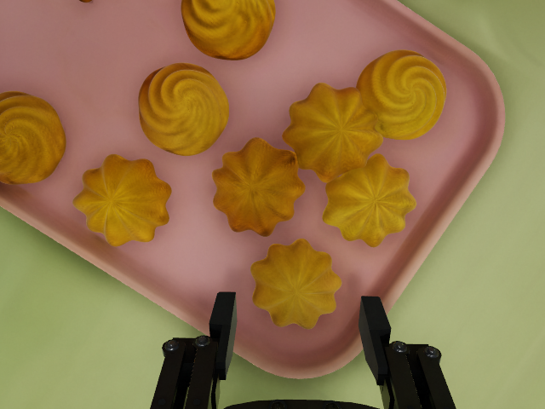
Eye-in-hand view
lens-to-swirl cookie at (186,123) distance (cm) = 20.0
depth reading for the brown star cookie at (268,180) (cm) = 20.1
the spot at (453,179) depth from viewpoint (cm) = 21.4
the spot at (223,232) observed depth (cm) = 21.9
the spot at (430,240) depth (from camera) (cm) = 20.9
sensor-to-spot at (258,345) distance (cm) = 22.2
